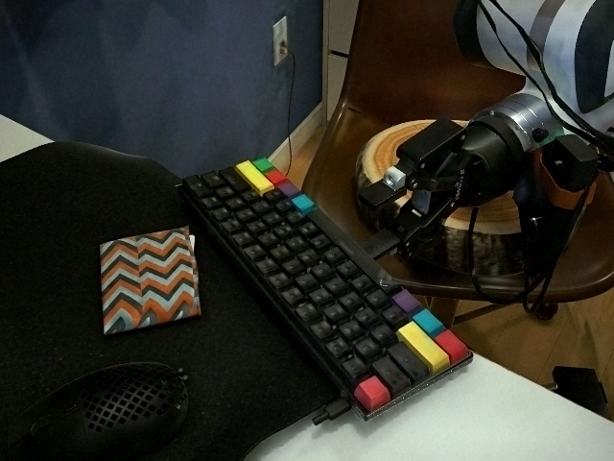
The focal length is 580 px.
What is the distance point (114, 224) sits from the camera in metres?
0.550

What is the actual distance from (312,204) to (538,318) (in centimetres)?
103.7

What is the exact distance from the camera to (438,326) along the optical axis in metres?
0.431

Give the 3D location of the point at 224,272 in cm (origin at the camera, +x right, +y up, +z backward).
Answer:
(-7.2, -3.6, -50.5)

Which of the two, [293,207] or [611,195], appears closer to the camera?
[293,207]

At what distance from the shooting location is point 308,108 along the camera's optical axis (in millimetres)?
1909

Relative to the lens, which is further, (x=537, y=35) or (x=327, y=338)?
(x=537, y=35)

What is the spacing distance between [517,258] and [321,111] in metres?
1.240

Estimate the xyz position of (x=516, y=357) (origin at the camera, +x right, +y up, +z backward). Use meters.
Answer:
(0.475, -0.288, -1.309)

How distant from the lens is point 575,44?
1.716 feet

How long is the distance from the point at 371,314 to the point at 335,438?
0.304ft

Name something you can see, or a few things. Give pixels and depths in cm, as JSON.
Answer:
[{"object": "black keyboard", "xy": [277, 239], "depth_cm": 48.9}, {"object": "computer mouse", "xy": [83, 406], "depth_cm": 38.2}]

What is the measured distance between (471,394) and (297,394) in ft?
0.418

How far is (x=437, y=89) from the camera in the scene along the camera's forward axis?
1144 millimetres

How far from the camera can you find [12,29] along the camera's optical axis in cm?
85.6

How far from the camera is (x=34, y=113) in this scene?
0.938m

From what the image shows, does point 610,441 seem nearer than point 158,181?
Yes

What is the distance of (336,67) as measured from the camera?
1.789 metres
